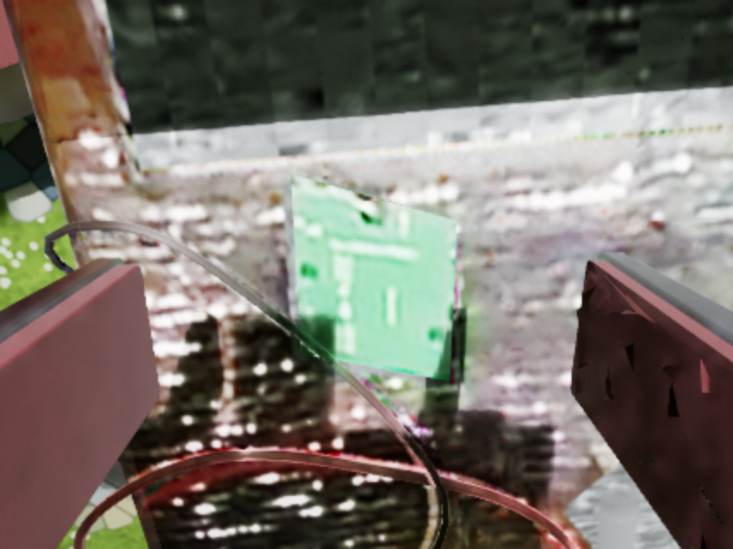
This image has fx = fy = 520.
The green circuit board located at (373, 261) and the spot at pixel (615, 378): distance? Report lengths in inches.
3.1 in
Pick the farther one: the green circuit board located at (373, 261) or the spot at pixel (611, 361).
The green circuit board located at (373, 261)
The spot at pixel (615, 378) is how far from the camera? Report lengths in inches.
2.5 in
Tell me how far into the scene the spot at pixel (9, 100) sits, measured from the camera. Report lengths in inches.
23.8 in
